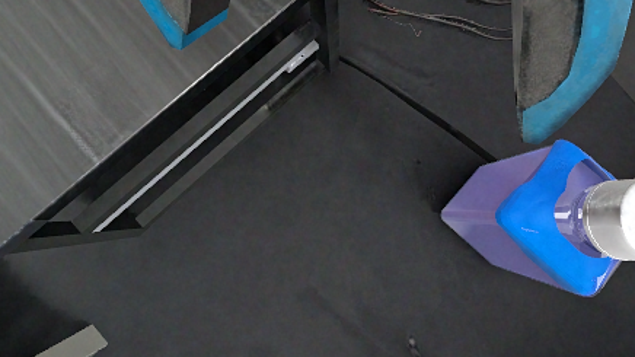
- Find the depth of the surface at (530,98). [millimetres]
- 86 millimeters, roughly.
- So which is further, the surface at (476,28) or the surface at (60,12)?
- The surface at (476,28) is further.
- Relative to the camera, is the bottle near (503,204) farther off than the surface at (235,187)? Answer yes or no.
- no
- Judge whether the surface at (444,91) lies more than 160 millimeters away from the camera. Answer yes or no.
- yes
